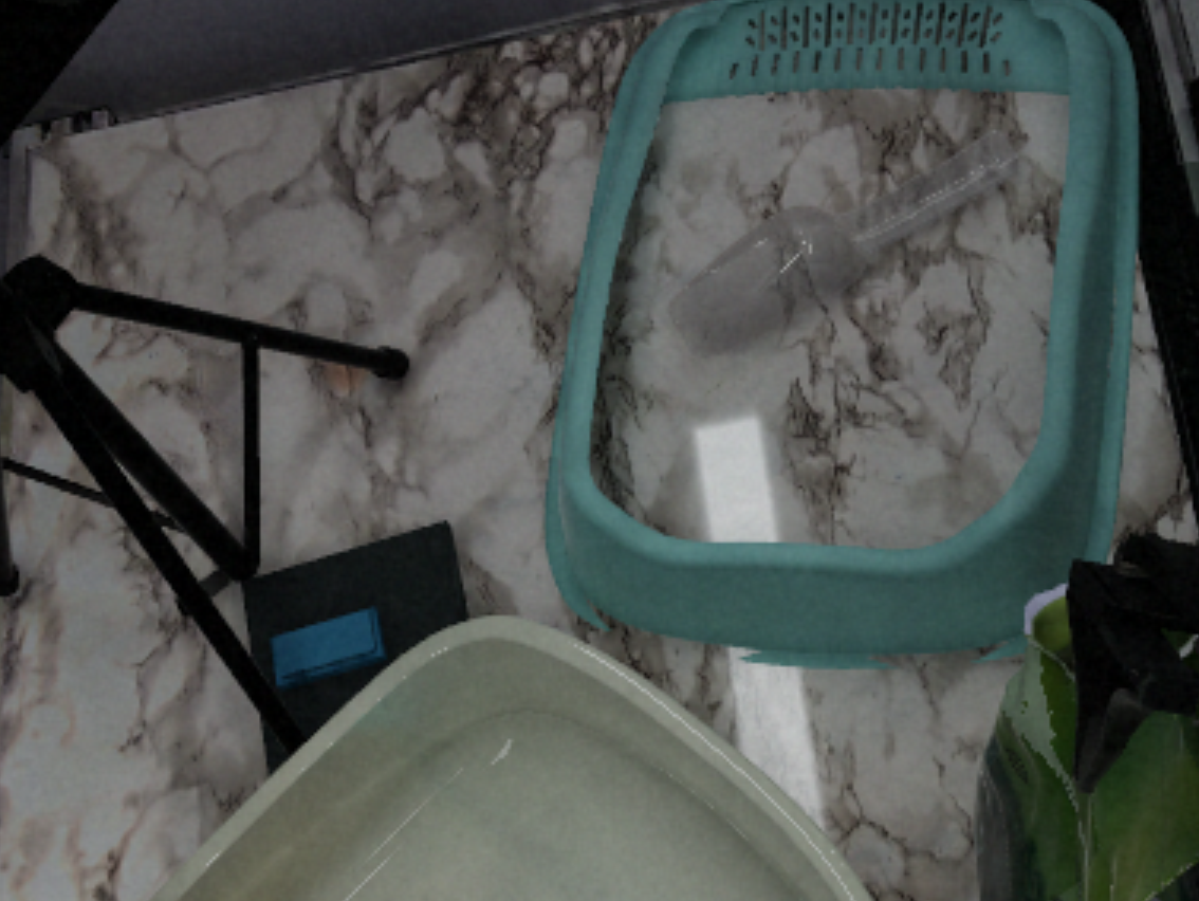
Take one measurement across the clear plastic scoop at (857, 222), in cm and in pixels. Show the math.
True size ≈ 22.5 cm
Opposite edges: (678, 330), (1002, 136)
Size in the image = sqrt((1002 - 678)^2 + (330 - 136)^2) = 378 px
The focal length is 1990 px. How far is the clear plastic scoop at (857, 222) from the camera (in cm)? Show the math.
Distance from the camera = focal length * true size / size in the image = 1990 * 22.5 / 378 = 118.5 cm
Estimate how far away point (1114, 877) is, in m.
0.775
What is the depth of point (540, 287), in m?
1.226
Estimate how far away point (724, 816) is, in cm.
103.3
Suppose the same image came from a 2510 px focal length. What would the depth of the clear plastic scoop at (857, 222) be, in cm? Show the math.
Distance from the camera = focal length * true size / size in the image = 2510 * 22.5 / 378 = 149.4 cm
